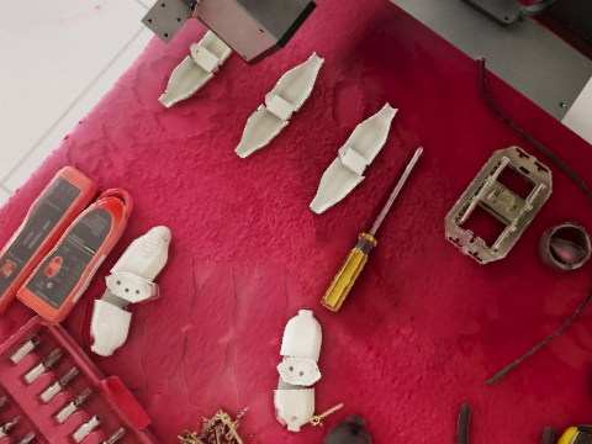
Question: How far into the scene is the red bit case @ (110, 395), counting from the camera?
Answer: 533 millimeters

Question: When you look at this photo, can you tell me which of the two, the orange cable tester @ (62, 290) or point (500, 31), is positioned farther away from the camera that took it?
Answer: Point (500, 31)

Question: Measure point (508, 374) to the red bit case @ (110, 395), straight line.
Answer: 353 millimeters

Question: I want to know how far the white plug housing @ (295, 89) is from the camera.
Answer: 611 millimeters

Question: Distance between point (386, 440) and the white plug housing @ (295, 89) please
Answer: 339 millimeters

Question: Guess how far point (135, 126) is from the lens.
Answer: 605 millimeters

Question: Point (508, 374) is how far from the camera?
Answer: 564 millimeters

